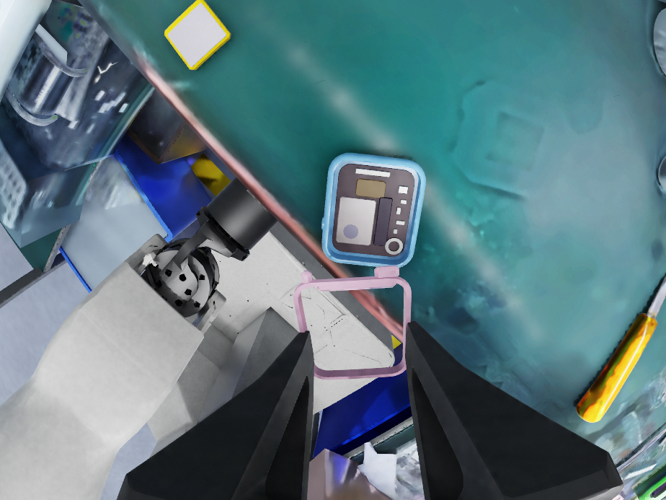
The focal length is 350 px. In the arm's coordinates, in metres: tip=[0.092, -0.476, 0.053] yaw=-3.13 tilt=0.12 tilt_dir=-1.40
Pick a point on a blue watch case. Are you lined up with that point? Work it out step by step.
Blue watch case: at (370, 226)
Going straight down, the gripper lands at: (358, 271)
Offset right in the image ≈ 0.006 m
Offset up in the image ≈ 0.024 m
Image right, in the arm's axes = (cos(yaw), sin(yaw)) = (cos(-3.13), sin(-3.13)) = (-1.000, -0.012)
Image up, in the arm's axes = (-sin(yaw), cos(yaw)) = (0.012, -1.000)
Move = offset right × image right + offset up × image up = 0.006 × (-1.000, -0.012) + 0.024 × (0.012, -1.000) = (-0.006, -0.024) m
Goal = tip + move = (0.092, -0.476) + (-0.006, -0.024) = (0.086, -0.500) m
Distance to move = √((-0.006)² + (-0.024)²) = 0.025 m
Lined up (within 0.02 m)? 0.025 ≥ 0.02, so no
